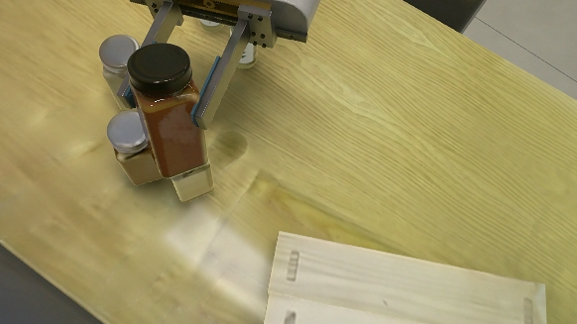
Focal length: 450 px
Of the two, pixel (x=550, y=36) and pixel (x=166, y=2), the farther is pixel (x=550, y=36).
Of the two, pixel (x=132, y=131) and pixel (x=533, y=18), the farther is pixel (x=533, y=18).
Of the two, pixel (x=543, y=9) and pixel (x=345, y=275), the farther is pixel (x=543, y=9).
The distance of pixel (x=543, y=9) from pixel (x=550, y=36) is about 12 cm.
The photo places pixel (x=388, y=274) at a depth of 48 cm.
